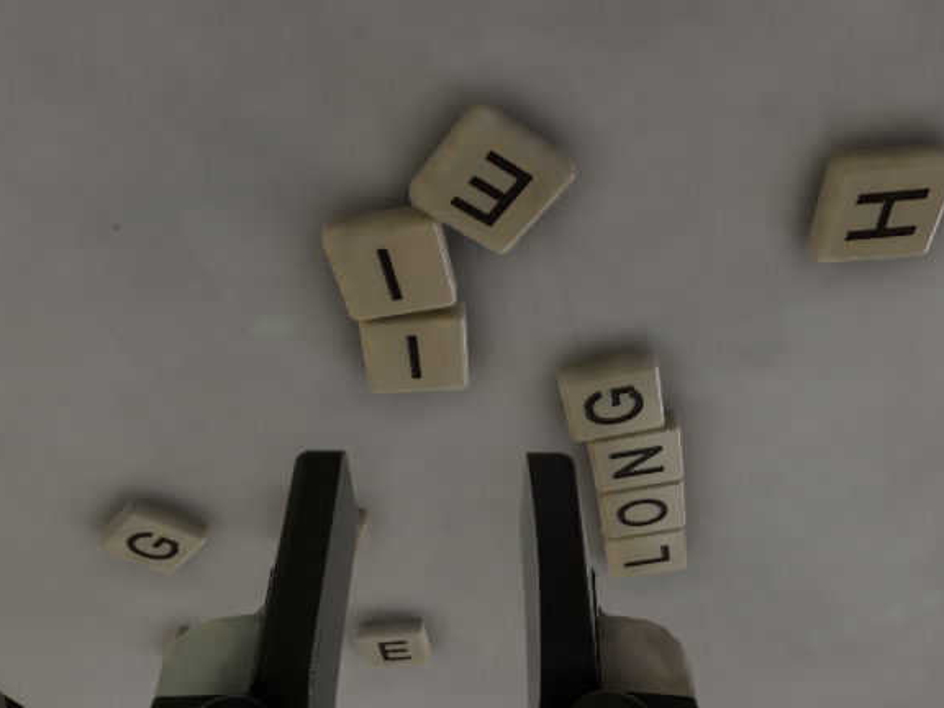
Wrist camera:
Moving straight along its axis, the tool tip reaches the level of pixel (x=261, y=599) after 3.1 centimeters.
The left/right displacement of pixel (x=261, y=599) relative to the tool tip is 5.0 centimeters to the left.
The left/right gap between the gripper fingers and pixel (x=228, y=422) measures 4.4 centimeters to the left.
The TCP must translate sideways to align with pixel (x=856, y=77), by 6.3 centimeters to the right.
